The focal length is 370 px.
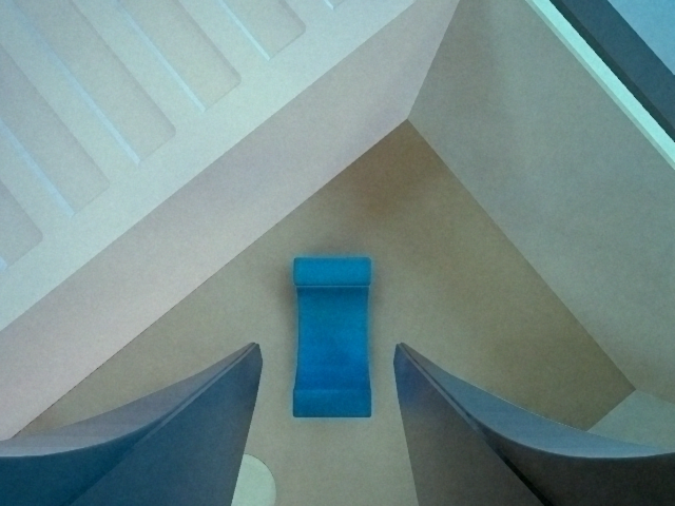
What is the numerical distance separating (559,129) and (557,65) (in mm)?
18

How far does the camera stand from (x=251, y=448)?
0.17m

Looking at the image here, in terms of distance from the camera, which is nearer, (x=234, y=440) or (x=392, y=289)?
(x=234, y=440)

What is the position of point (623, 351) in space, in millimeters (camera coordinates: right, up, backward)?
(118, -41, -153)

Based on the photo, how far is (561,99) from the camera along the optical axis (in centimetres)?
9.2

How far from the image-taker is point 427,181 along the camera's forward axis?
0.17m

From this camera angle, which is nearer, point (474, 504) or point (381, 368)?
point (474, 504)

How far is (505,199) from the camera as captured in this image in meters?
0.15

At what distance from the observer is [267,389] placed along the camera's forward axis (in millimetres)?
168

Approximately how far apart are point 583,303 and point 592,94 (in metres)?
0.10

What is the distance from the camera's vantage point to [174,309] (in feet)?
0.56

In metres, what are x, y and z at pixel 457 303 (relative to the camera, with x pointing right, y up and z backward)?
(0.054, -0.023, -0.169)

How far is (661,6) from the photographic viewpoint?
63.7cm

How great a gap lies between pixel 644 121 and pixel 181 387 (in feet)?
0.37

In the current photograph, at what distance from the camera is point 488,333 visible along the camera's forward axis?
16.9cm

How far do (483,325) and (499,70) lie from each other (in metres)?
0.11
